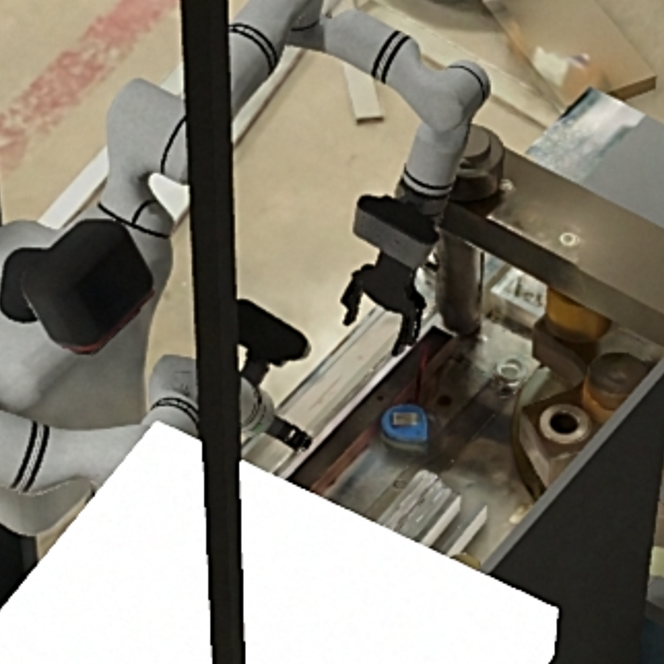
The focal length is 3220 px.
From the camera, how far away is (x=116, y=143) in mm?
3336

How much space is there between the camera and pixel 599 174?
4.013 m

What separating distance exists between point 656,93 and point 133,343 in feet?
6.825

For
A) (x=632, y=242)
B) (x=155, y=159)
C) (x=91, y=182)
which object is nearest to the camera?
(x=155, y=159)

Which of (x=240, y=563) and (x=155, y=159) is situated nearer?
(x=240, y=563)

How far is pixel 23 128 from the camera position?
517.6cm

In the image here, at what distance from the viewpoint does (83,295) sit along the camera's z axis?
10.295 feet

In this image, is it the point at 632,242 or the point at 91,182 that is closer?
the point at 632,242

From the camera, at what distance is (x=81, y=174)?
5101mm

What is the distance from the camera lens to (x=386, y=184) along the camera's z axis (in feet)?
16.725

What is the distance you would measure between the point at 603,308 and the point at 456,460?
262mm

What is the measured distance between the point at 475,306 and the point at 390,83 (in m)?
0.426

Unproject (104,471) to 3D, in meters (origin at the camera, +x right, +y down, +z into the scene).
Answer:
(-0.220, 0.134, 3.115)

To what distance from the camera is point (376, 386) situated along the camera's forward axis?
3.746 metres

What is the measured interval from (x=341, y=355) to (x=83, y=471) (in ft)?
2.298

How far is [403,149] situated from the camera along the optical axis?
5.149 meters

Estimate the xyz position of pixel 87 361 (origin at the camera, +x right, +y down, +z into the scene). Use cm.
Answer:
(-24.8, 3.0, 326.9)
